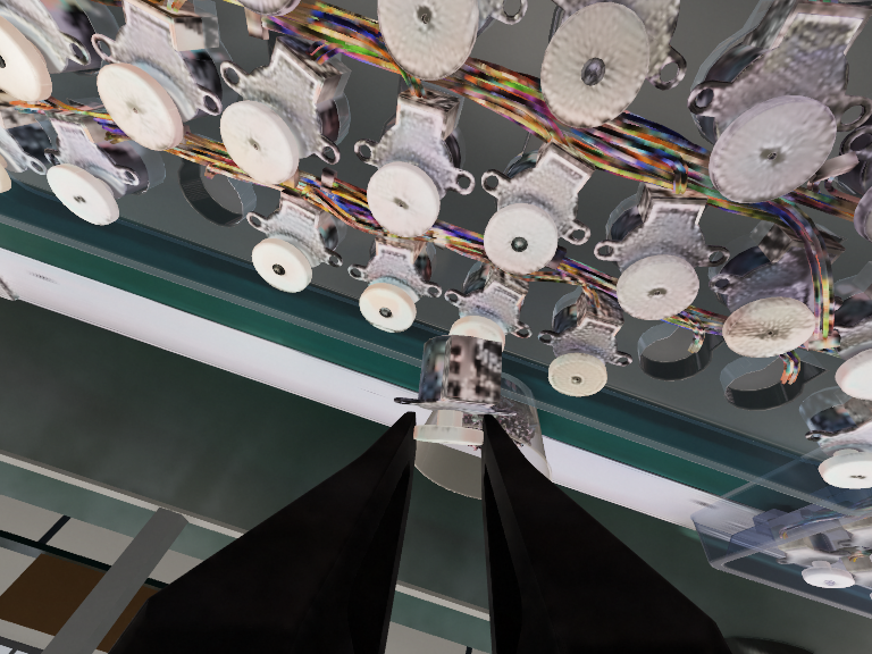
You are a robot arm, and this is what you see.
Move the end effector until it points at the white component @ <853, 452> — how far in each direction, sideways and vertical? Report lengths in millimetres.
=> right: 163, down: 29
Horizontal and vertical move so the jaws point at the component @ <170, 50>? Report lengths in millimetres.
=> left: 78, up: 106
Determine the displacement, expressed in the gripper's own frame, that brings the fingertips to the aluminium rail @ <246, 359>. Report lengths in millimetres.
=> left: 142, down: 44, forward: 115
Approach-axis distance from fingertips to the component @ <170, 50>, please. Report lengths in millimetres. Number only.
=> 33
